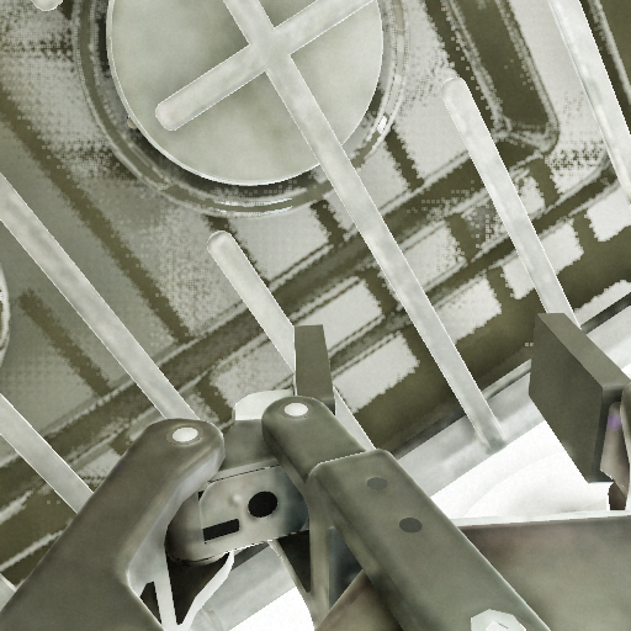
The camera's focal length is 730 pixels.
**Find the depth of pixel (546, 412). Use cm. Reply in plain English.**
16.4 cm or so.

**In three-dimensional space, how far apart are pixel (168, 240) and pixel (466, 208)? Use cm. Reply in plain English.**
The distance is about 13.4 cm.

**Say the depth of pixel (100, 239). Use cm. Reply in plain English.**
It's 31.3 cm away.

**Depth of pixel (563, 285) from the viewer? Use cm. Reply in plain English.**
Close to 34.1 cm.

